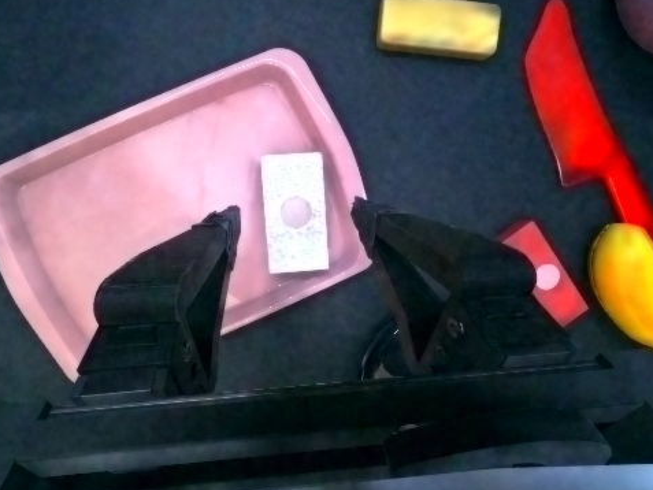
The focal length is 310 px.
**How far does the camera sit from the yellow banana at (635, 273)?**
about 217 millimeters

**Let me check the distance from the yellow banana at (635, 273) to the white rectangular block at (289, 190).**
about 220 millimeters

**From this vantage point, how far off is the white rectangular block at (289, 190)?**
about 177 millimeters

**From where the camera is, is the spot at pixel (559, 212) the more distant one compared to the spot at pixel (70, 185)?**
yep

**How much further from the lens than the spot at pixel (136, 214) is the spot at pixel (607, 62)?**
about 44 millimeters

